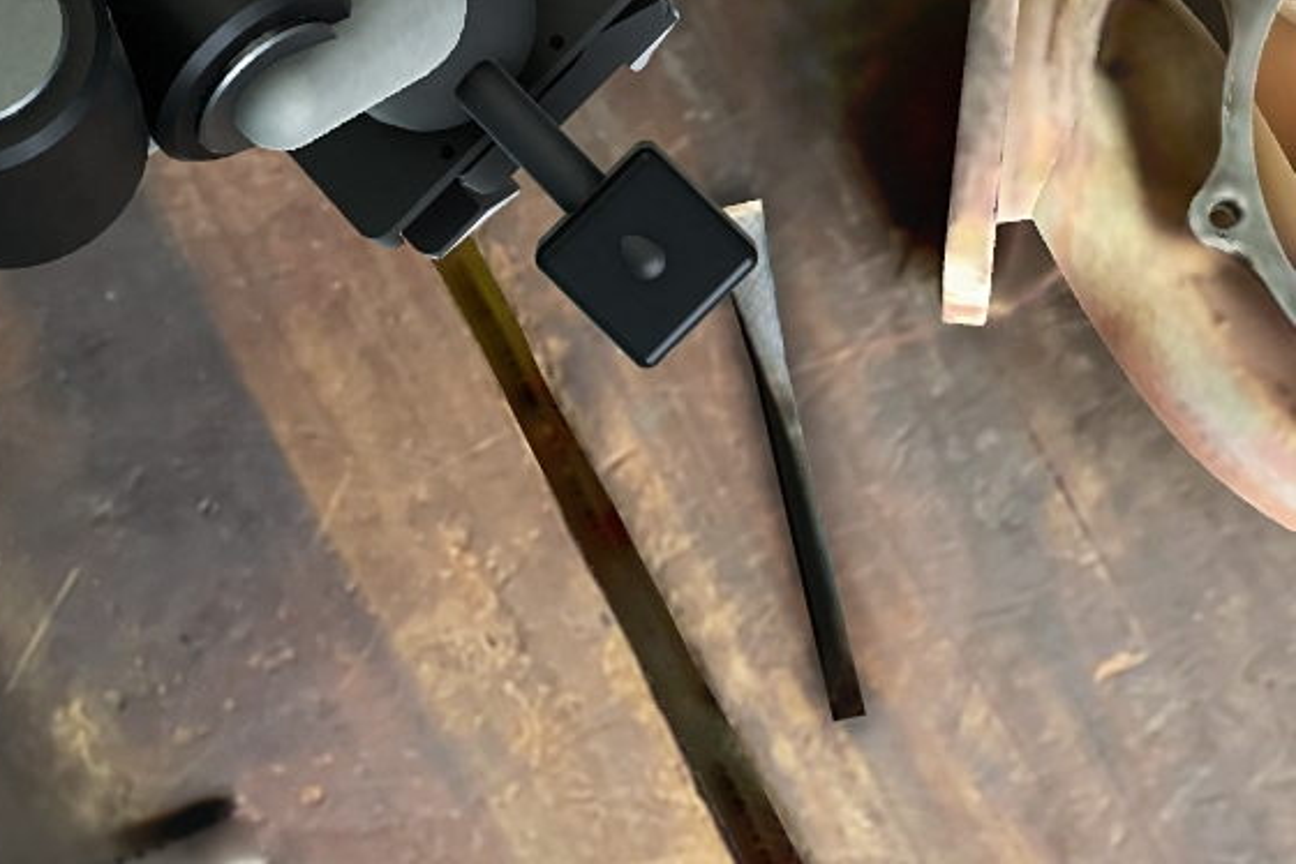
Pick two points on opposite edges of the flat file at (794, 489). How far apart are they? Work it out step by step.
Actual size: about 15.0 cm
Endpoints: (737, 205), (842, 720)
Apparent size = sqrt((842 - 737)^2 + (720 - 205)^2) = 526 px
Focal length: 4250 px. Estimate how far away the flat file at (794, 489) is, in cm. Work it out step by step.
Depth = focal length * actual size / apparent size = 4250 * 15.0 / 526 = 121.2 cm
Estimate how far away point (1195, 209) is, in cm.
109.9
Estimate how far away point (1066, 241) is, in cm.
112.7
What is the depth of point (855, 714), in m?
1.179
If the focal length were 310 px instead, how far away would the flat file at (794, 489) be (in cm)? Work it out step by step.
Depth = focal length * actual size / apparent size = 310 * 15.0 / 526 = 8.8 cm
